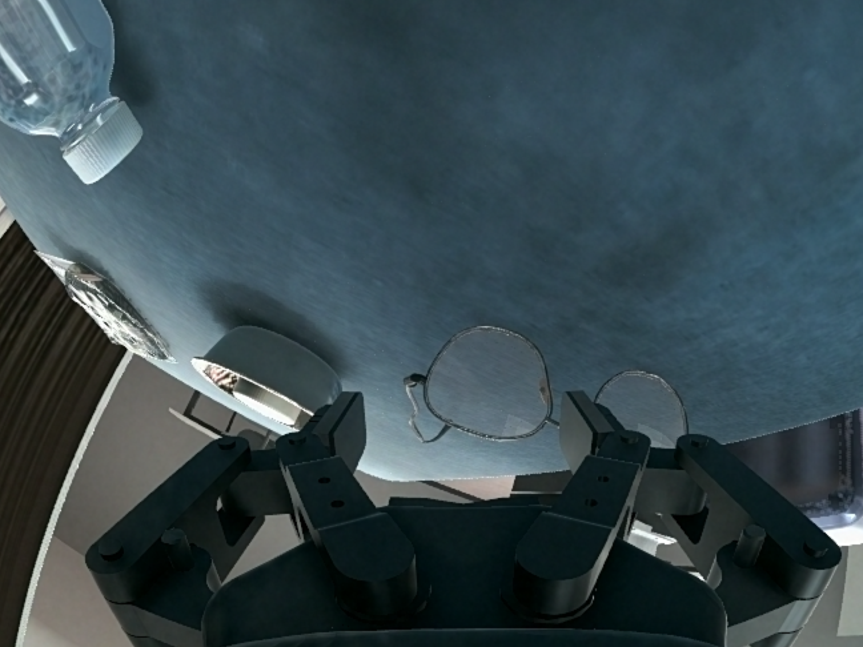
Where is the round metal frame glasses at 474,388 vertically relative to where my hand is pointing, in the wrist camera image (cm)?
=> 0.3 cm up
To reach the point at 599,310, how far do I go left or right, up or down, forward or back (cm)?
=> 5.3 cm to the right, 3.5 cm up, 1.7 cm forward
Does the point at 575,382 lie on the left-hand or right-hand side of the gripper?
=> right
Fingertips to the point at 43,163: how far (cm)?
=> ~33.8 cm
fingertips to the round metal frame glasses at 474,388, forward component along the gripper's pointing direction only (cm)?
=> ~2.3 cm
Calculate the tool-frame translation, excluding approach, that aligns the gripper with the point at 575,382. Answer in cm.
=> 5.9 cm to the right, 1.1 cm down
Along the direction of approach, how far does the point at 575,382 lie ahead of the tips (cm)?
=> ~6.7 cm
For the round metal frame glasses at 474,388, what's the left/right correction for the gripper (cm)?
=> 0.5 cm to the right
